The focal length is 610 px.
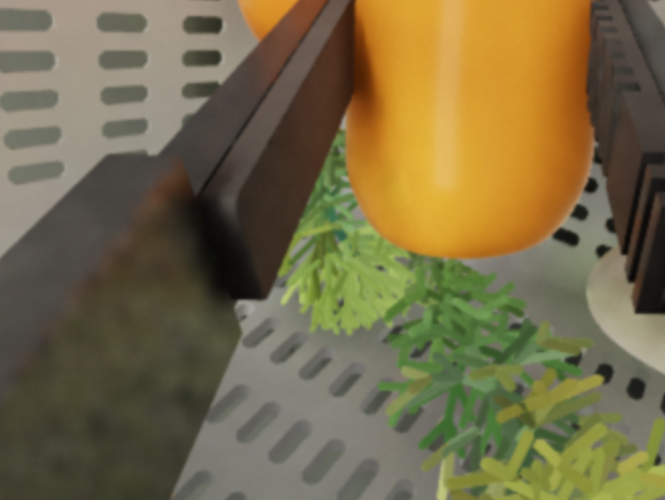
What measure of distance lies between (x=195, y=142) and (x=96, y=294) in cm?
2.2

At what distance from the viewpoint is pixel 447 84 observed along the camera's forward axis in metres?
0.078

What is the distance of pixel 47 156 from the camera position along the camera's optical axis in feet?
0.436

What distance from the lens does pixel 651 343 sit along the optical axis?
9.5 cm

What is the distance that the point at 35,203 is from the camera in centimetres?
13.6

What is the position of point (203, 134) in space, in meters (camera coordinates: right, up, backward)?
(-0.011, 0.011, -0.059)

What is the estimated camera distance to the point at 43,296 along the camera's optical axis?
0.038 m

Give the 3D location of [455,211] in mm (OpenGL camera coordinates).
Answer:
(17, 6, -81)

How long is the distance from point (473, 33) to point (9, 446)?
0.065m

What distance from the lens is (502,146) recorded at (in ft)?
0.255

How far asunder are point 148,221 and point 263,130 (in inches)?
0.70

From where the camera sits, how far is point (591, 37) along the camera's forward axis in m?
0.076

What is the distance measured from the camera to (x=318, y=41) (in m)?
0.074

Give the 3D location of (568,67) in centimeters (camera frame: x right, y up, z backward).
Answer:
(3.2, 2.5, -7.7)

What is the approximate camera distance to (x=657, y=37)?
6.5 centimetres

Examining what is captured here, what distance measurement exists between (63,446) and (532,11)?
68mm
